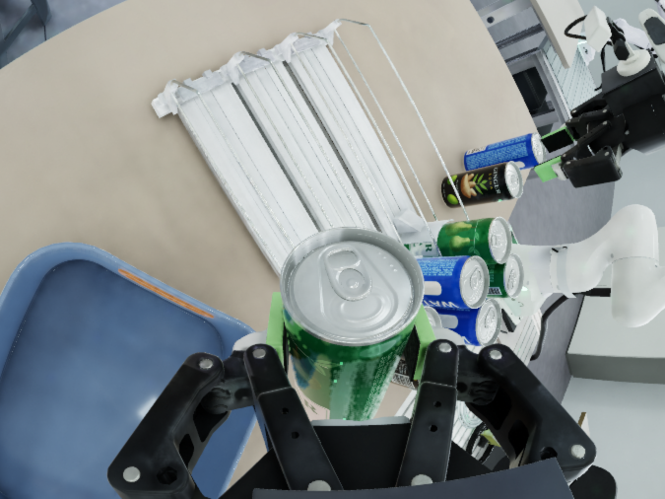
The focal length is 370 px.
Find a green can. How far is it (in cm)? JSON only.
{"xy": [353, 309], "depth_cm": 12.4}
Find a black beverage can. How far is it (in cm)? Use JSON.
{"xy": [482, 179], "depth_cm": 47.3}
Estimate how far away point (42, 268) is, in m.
0.23
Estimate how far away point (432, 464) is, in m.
0.08
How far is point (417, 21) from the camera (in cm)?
57.5
